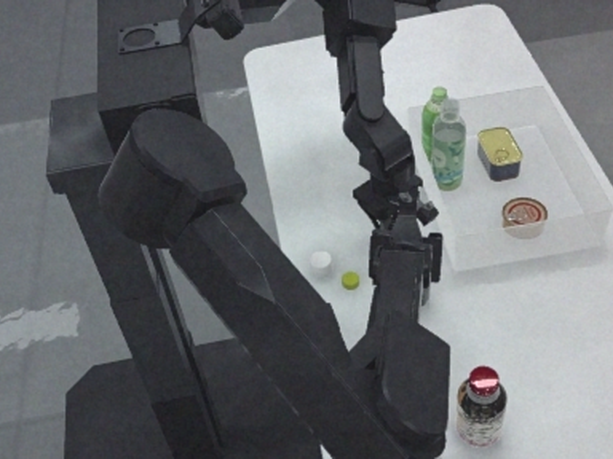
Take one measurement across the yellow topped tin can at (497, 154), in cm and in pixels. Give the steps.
True size ≈ 7.1 cm
Edges: (482, 162), (517, 145)
Size in pixels = √((517 - 482)² + (162 - 145)²) = 39 px
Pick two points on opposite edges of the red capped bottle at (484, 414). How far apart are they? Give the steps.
True size ≈ 6.3 cm
Edges: (456, 410), (504, 417)
Size in pixels = √((504 - 456)² + (417 - 410)²) = 49 px
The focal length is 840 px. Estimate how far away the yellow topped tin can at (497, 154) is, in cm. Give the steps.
Depth = focal length · true size / size in pixels = 840 · 7.1 / 39 = 152.9 cm
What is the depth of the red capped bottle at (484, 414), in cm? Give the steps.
Depth = focal length · true size / size in pixels = 840 · 6.3 / 49 = 108.0 cm
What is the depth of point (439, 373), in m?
0.86
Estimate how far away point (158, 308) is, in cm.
128.4
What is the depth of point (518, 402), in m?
1.21
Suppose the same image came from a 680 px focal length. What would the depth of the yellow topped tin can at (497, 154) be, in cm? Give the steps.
Depth = focal length · true size / size in pixels = 680 · 7.1 / 39 = 123.8 cm
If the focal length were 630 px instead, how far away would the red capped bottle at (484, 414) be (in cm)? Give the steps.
Depth = focal length · true size / size in pixels = 630 · 6.3 / 49 = 81.0 cm
